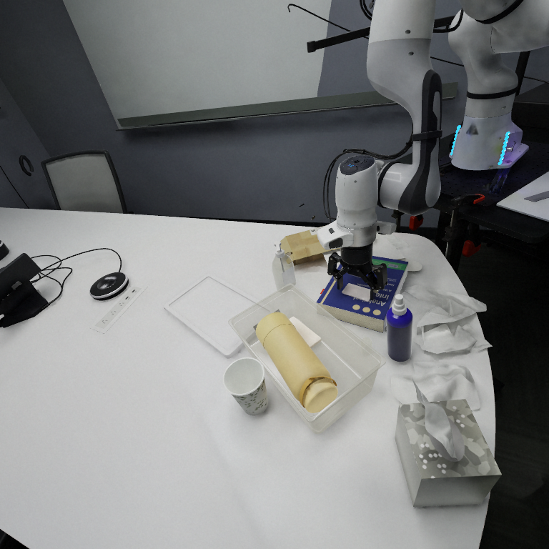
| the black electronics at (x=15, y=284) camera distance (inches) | 43.0 |
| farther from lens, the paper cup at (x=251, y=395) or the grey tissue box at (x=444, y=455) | paper cup |
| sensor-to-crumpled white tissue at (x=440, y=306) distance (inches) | 32.2 |
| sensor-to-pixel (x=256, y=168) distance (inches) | 91.6 |
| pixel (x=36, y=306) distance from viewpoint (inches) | 44.6 |
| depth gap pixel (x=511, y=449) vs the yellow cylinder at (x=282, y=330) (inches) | 16.9 |
